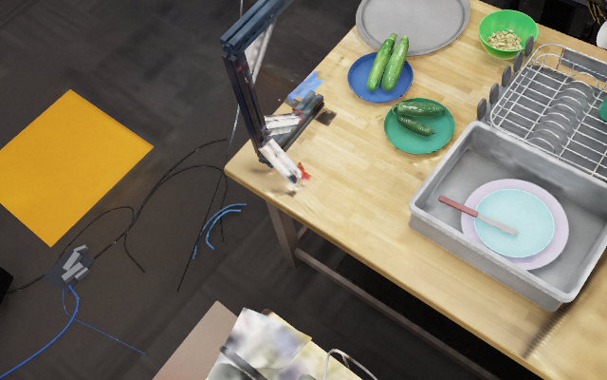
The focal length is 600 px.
Q: distance from camera to the table knife @ (443, 200), in centimeters? Number only.
A: 143
Q: What's the depth to the long green vegetable @ (394, 76), in centimeters? Number only.
A: 165
Q: depth from camera for the light blue plate @ (525, 218)
(in centimeters) Number only.
A: 142
Q: Report the point-to-point distance between the light blue plate @ (525, 218) and the point at (507, 225). (in centimeters) Number only.
A: 5
Q: As seen in the photo, which lies farther from the camera: the point at (593, 12) or the green bowl @ (492, 25)?
A: green bowl @ (492, 25)
